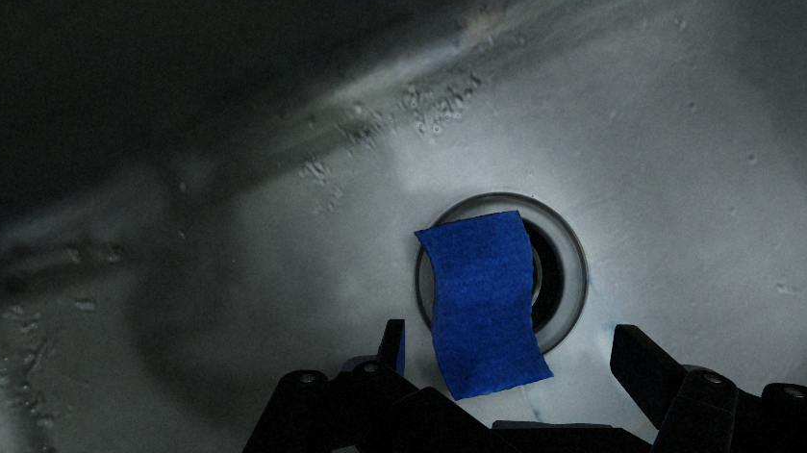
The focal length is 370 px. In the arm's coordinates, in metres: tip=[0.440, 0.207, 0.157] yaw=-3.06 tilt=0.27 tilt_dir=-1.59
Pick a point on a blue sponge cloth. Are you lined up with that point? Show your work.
Blue sponge cloth: pixel (479, 247)
Where the gripper would land: (478, 308)
Gap right in the picture ≈ 0.000 m
Gap up in the picture ≈ 0.040 m
Picture right, in the arm's axes = (cos(yaw), sin(yaw)) = (cos(-3.06), sin(-3.06)) = (-0.997, -0.082)
Picture up, in the arm's axes = (-sin(yaw), cos(yaw)) = (0.082, -0.997)
Move = gap right × picture right + gap up × picture up = 0.000 × (-0.997, -0.082) + 0.040 × (0.082, -0.997) = (0.003, -0.040) m
Target = tip + move = (0.440, 0.207) + (0.003, -0.040) = (0.443, 0.167) m
Length of the move = √(0.003² + (-0.040)²) = 0.040 m
Lined up (within 0.02 m)? 0.040 ≥ 0.02, so no
